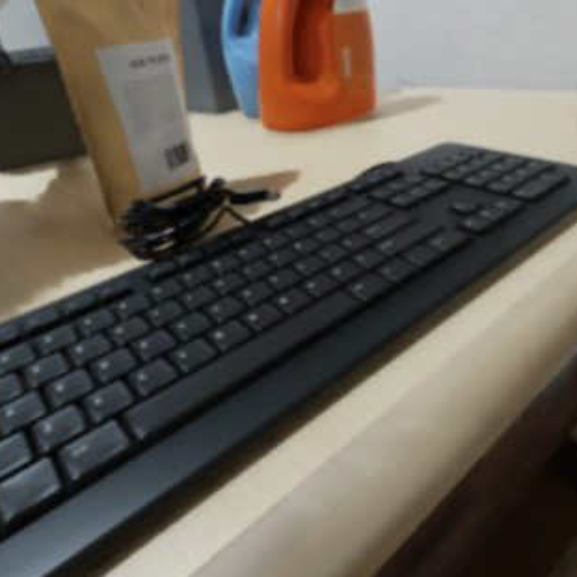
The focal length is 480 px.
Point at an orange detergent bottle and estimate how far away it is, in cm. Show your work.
Position in the image: (319, 38)
Endpoints: (259, 36), (372, 31)
Apparent size = sqrt((372 - 259)**2 + (36 - 31)**2) = 113 px
True size ~ 15.7 cm
Depth = focal length * true size / apparent size = 480 * 15.7 / 113 = 66.7 cm
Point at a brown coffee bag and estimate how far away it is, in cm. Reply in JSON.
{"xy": [134, 71], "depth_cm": 36.2}
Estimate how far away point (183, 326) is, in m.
0.224
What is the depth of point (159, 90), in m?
0.384
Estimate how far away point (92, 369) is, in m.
0.203
